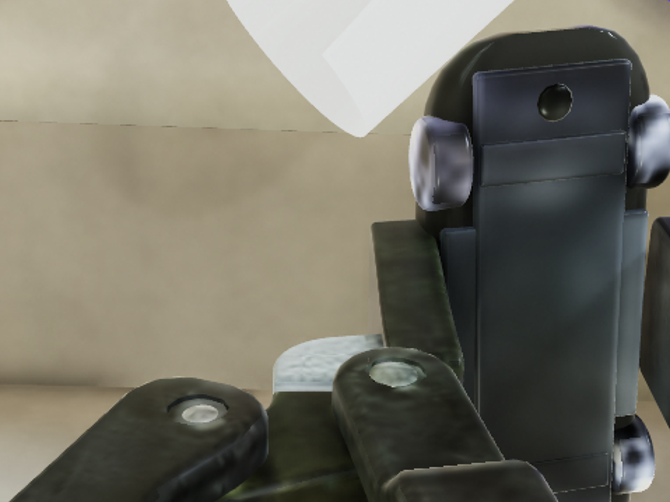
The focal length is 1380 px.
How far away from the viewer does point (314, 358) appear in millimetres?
142

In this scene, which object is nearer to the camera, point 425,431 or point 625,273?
point 425,431

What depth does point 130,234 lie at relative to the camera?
332mm

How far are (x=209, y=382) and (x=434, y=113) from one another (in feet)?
0.157

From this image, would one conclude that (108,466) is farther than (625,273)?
No

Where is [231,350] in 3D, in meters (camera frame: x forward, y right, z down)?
(0.346, -0.026, 0.025)

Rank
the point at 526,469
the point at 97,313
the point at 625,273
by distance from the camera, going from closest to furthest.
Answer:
1. the point at 526,469
2. the point at 625,273
3. the point at 97,313

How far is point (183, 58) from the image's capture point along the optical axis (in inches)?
12.44

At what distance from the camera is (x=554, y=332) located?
6.59 inches

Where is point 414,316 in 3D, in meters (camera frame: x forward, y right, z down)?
(0.145, 0.008, 0.007)

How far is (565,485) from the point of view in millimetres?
176

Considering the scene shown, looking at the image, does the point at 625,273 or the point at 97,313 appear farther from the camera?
the point at 97,313

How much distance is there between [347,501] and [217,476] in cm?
1.5

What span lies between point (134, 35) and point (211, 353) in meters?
0.083

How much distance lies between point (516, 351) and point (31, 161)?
0.186m

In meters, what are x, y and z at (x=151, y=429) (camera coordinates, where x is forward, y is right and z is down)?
(0.118, -0.016, 0.015)

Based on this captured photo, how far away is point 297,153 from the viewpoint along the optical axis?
0.326 metres

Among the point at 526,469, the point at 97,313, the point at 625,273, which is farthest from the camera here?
the point at 97,313

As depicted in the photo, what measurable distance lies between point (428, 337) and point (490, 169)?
26mm

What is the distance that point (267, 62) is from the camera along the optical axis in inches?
12.48

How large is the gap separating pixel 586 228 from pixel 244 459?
0.204ft

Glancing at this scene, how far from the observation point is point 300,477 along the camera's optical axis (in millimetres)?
122

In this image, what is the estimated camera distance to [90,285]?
0.338 m
